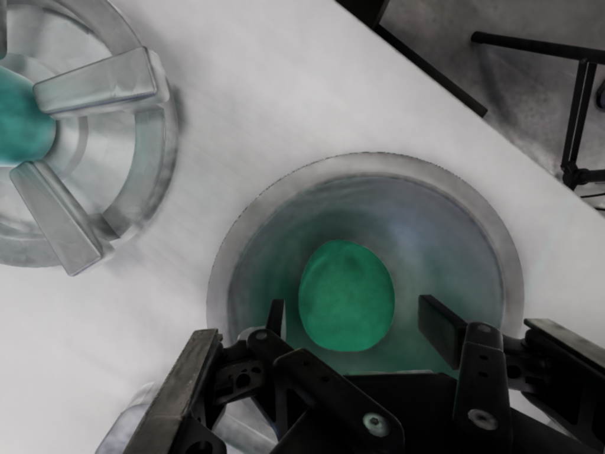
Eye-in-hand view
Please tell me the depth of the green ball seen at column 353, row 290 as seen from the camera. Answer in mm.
146 mm
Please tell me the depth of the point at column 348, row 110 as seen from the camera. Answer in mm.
129 mm
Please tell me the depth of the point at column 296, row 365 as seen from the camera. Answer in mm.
85 mm
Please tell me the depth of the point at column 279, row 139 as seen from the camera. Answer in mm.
131 mm
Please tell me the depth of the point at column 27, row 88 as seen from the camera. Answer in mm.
106 mm
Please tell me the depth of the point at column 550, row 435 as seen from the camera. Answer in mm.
67 mm
